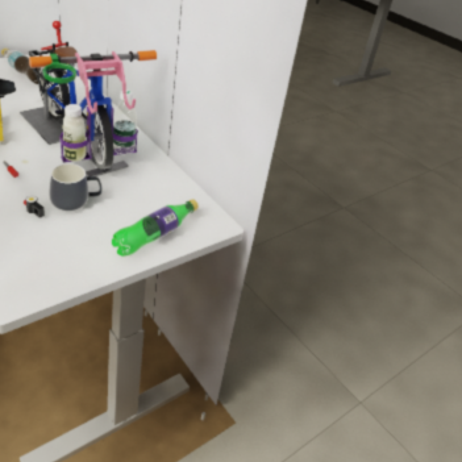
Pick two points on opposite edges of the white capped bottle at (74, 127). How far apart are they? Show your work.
True size: about 10.0 cm
Edges: (74, 103), (74, 143)
Apparent size = 143 - 103 = 40 px
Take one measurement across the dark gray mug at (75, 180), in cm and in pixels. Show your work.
True size: about 11.2 cm
Edges: (75, 164), (75, 208)
Apparent size = 208 - 164 = 44 px
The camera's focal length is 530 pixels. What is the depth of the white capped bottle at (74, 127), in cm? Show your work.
Depth = focal length * true size / apparent size = 530 * 10.0 / 40 = 132.5 cm
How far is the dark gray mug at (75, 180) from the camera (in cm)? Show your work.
Depth = focal length * true size / apparent size = 530 * 11.2 / 44 = 134.9 cm
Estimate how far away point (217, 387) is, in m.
1.676
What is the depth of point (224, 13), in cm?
119.3
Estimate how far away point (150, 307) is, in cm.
195.6
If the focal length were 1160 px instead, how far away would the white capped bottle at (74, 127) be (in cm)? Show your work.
Depth = focal length * true size / apparent size = 1160 * 10.0 / 40 = 290.0 cm
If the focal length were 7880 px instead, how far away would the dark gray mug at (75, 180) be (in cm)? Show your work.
Depth = focal length * true size / apparent size = 7880 * 11.2 / 44 = 2005.8 cm
